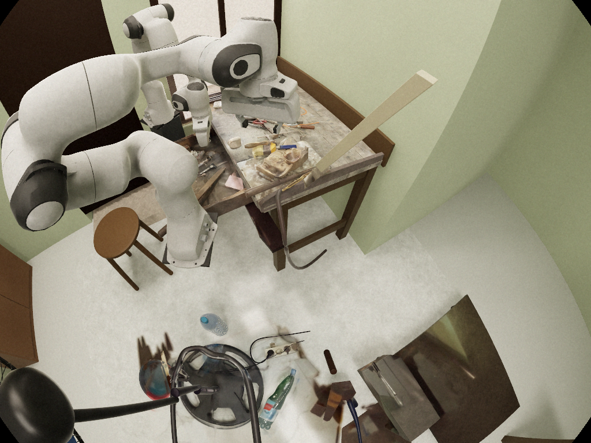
sensor-to-translucent plastic bottle seen at <217, 321> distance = 107.7 centimetres.
distance camera to the stool seen at <107, 243> = 102.6 centimetres.
the green plastic bottle seen at <273, 410> camera range = 98.8 centimetres.
3D dist the translucent plastic bottle seen at <217, 321> to the stool seen at <107, 243> = 72.2 centimetres.
